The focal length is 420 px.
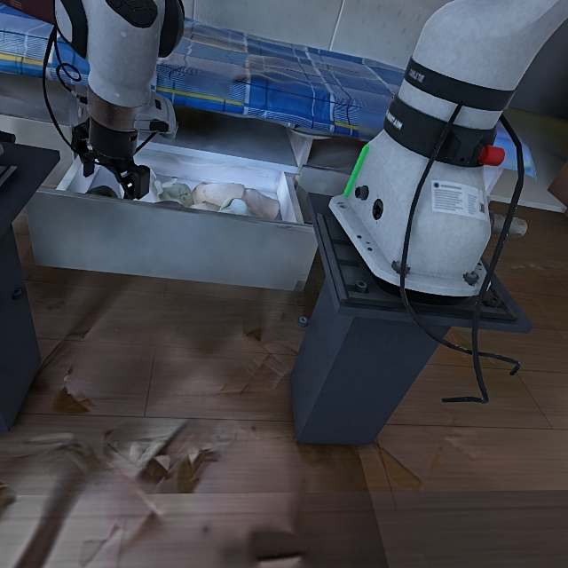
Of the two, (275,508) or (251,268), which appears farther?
(251,268)

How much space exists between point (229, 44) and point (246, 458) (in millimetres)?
953

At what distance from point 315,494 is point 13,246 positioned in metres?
0.558

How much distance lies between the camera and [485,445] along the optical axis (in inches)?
30.92

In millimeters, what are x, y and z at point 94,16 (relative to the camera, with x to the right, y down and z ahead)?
(-240, -339, 528)

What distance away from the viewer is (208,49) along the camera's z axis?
3.150ft

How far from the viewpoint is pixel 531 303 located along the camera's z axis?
120.2 cm

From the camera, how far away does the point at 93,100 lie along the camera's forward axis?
1.989 ft

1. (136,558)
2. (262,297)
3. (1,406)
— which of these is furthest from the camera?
(262,297)

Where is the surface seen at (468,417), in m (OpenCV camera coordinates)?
(0.365, 0.265, 0.827)

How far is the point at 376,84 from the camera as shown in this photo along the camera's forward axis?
102.5 centimetres

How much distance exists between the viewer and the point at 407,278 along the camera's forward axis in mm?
430

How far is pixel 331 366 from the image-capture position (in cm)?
56.9

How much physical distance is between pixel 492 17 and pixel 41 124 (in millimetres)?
820

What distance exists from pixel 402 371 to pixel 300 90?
0.598 metres

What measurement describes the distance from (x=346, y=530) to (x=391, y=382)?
0.751ft

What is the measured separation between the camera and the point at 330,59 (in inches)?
45.81

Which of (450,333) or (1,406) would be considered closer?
(1,406)

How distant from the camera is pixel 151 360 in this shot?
2.502 feet

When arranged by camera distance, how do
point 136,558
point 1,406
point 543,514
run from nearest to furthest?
point 136,558
point 1,406
point 543,514

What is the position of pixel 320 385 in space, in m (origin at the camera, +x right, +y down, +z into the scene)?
(0.053, 0.147, 0.604)

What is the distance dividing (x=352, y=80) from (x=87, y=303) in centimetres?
78.9

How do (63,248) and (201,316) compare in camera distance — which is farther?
(201,316)
